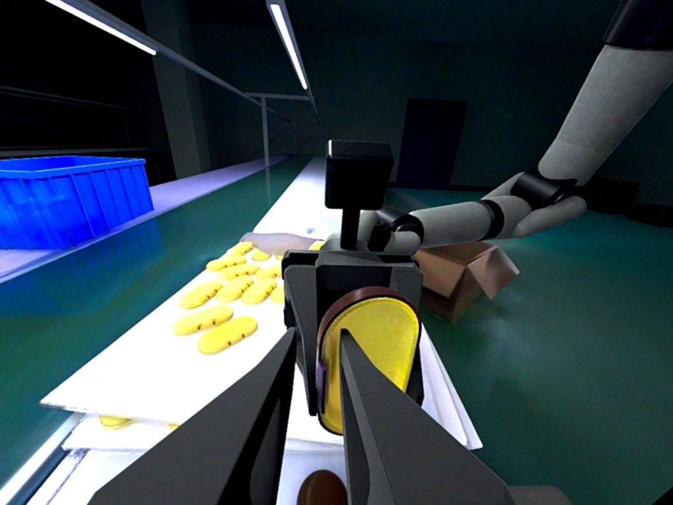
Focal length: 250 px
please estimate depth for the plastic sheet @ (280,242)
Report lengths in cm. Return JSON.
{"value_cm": 63.1}
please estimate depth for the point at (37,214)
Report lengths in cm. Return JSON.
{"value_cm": 58.2}
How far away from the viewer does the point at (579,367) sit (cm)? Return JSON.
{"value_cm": 136.8}
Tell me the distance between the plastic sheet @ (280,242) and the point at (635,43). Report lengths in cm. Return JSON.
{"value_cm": 62.1}
